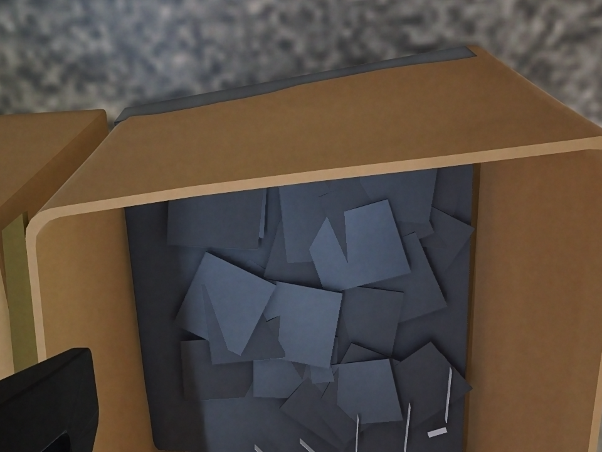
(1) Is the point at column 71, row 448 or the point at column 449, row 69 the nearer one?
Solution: The point at column 71, row 448.
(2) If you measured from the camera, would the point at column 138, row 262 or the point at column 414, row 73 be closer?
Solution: The point at column 414, row 73.
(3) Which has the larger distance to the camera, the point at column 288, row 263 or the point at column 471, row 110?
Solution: The point at column 288, row 263.
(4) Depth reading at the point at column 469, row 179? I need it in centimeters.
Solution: 61 cm.
